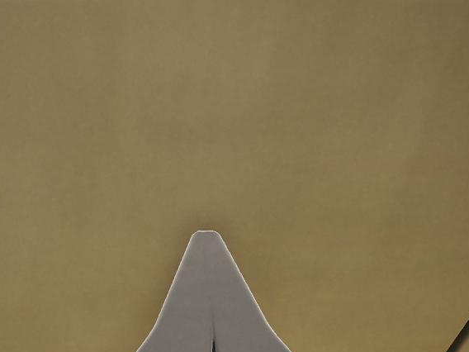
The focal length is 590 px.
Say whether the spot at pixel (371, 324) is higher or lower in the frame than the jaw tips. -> In the frame, the spot at pixel (371, 324) appears lower than the jaw tips.
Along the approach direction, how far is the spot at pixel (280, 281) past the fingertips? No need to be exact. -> Roughly 1 cm ahead of the tips.
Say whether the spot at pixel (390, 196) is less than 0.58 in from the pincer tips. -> No
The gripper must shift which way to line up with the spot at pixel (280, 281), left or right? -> Easy: right.
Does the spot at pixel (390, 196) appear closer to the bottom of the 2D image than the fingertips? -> No.
